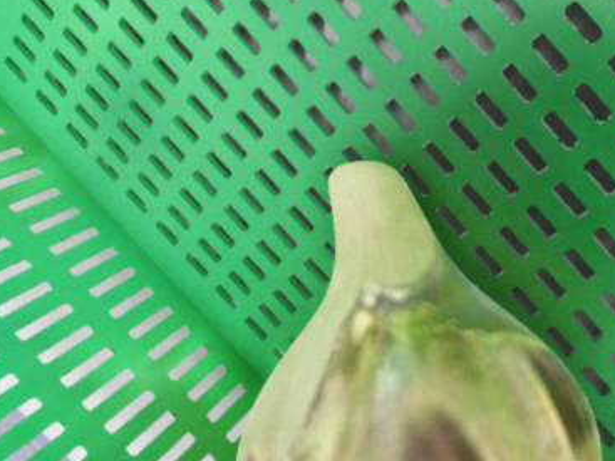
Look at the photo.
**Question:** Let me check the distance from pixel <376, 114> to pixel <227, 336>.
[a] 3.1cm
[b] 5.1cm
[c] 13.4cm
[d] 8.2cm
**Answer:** [d] 8.2cm

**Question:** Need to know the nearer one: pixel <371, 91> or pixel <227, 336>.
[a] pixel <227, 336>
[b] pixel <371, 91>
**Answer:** [b] pixel <371, 91>

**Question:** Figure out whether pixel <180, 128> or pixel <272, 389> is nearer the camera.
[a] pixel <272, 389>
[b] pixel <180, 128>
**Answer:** [a] pixel <272, 389>

